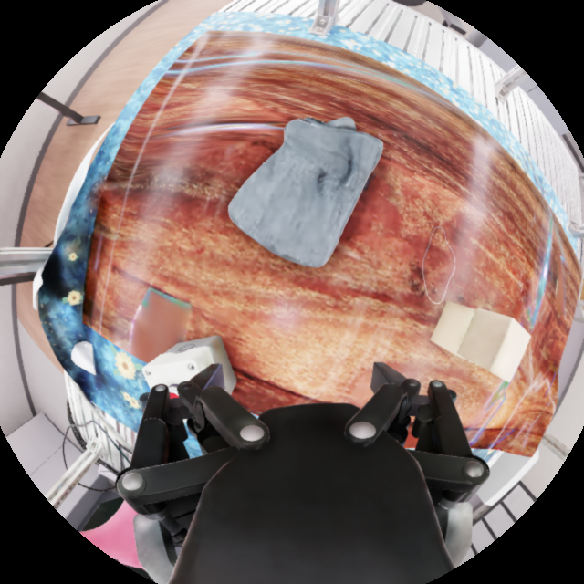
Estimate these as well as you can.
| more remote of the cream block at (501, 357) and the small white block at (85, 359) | small white block |
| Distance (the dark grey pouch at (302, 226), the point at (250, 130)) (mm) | 153 |
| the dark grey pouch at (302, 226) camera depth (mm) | 225 |
